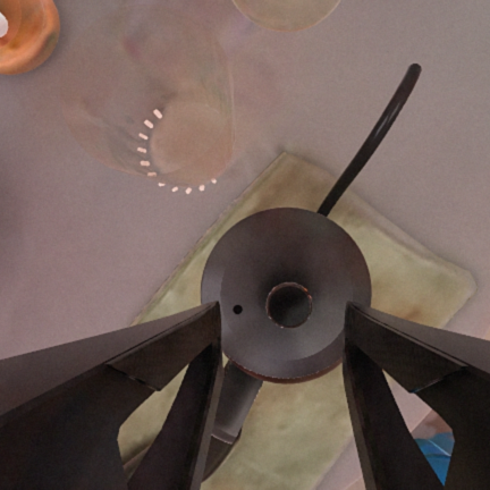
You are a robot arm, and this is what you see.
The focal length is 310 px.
### Confirm or deny: the clear glass tumbler is wider than 5.5 centimetres.
Yes.

### depth from camera for the clear glass tumbler
22.7 centimetres.

